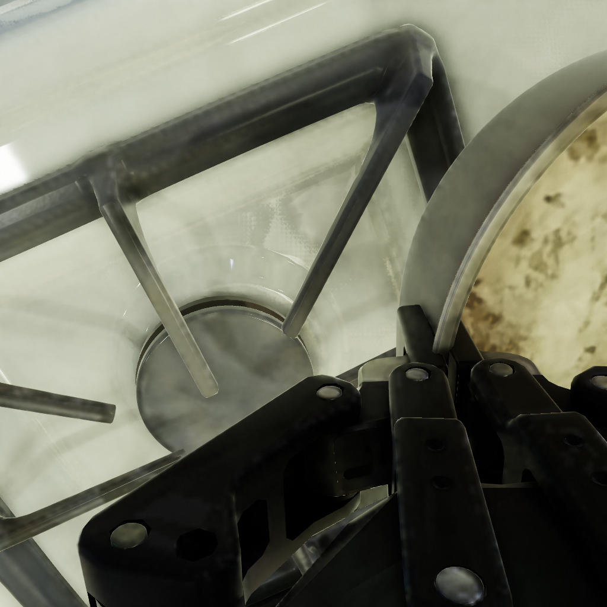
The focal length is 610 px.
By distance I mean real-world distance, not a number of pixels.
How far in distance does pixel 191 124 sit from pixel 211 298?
83 millimetres

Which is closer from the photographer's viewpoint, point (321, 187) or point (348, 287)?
point (321, 187)

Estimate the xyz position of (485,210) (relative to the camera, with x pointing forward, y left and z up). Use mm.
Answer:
(139, -41, 21)

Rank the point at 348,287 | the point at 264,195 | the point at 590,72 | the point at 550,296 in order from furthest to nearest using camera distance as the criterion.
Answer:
the point at 348,287
the point at 264,195
the point at 550,296
the point at 590,72

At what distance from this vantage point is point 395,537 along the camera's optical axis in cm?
8.7

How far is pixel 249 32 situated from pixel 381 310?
14.5 centimetres

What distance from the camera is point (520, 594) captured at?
0.077 m

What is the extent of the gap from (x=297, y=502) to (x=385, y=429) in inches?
0.93

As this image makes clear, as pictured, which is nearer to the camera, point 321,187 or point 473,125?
point 473,125

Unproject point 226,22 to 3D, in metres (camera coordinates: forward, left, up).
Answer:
(0.215, 0.027, 0.098)

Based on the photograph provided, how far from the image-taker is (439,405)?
113mm

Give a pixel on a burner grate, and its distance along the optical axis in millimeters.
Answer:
[251, 120], 224 millimeters

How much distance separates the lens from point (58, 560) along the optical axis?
0.981 ft

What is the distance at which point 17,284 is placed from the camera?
26.1 cm

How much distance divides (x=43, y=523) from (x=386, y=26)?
0.778ft

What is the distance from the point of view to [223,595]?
8.2 cm

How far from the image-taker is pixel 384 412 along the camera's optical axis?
0.400 ft

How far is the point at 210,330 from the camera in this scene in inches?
10.46
